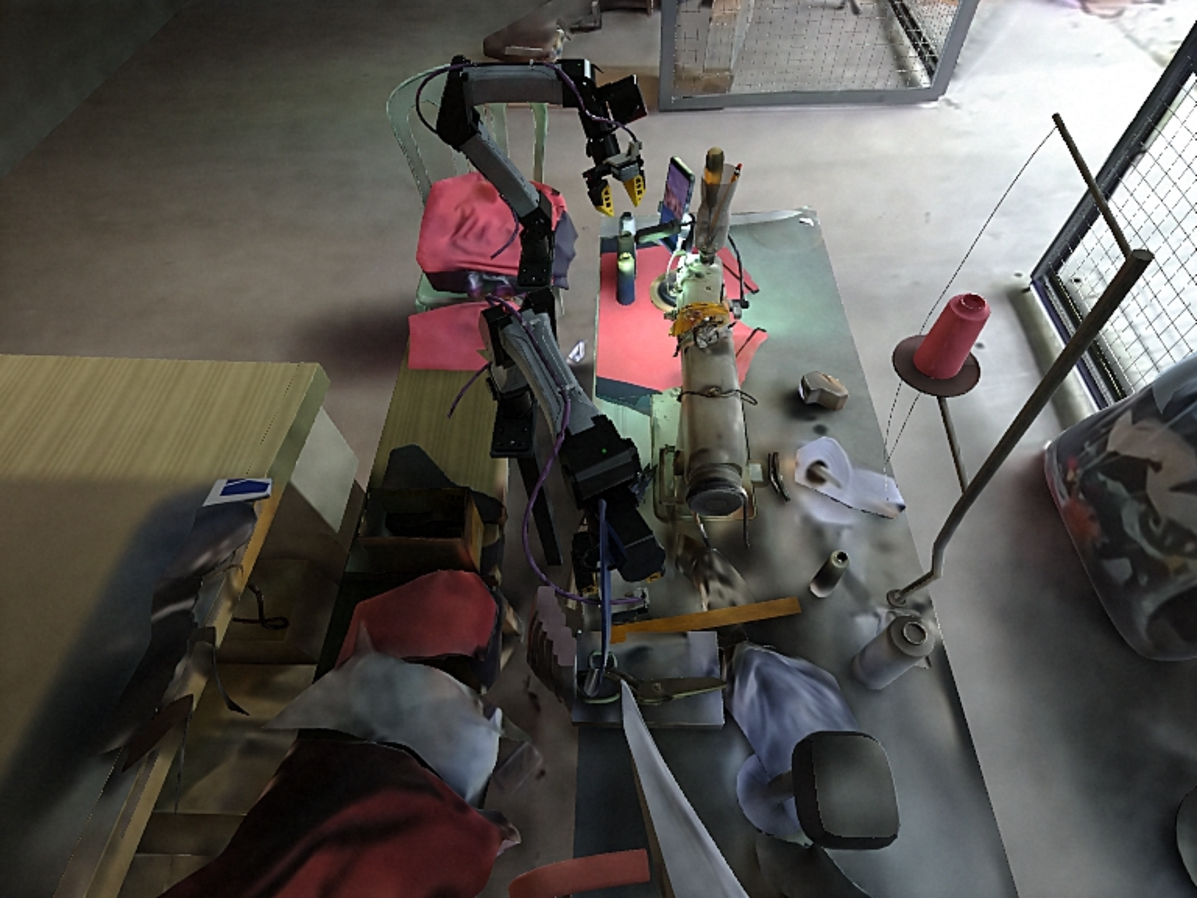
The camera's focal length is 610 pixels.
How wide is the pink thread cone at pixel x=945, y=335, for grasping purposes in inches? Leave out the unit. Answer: 2.1
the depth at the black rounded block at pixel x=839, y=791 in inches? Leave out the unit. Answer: 23.5
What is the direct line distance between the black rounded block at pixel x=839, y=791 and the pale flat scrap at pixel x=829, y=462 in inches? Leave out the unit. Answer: 23.3
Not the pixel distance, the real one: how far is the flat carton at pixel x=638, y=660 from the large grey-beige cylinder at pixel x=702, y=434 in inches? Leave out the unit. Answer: 13.5
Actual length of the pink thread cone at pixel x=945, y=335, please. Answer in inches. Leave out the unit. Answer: 4.6
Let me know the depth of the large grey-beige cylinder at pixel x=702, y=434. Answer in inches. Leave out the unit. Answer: 35.2
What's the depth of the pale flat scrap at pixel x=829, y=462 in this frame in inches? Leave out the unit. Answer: 42.1
